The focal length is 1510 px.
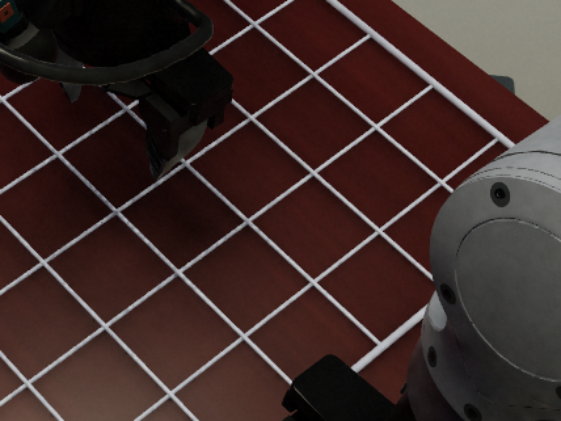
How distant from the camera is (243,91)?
862 mm

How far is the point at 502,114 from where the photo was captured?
0.872 meters

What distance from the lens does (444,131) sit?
2.824 ft

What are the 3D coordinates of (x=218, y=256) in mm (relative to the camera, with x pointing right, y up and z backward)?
(-33, -24, -797)

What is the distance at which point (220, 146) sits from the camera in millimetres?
838

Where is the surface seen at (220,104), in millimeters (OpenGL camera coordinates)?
(-28, 49, -700)

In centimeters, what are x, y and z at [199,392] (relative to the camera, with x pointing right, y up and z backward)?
(-4.0, -9.0, -75.1)

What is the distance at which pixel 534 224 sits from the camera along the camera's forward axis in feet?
1.393

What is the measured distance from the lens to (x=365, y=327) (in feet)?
2.567

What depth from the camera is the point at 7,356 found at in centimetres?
75.0

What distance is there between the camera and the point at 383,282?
799 mm

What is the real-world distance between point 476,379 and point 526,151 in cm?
7.9

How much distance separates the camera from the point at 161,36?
0.698 metres

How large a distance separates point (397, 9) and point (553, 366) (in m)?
0.496
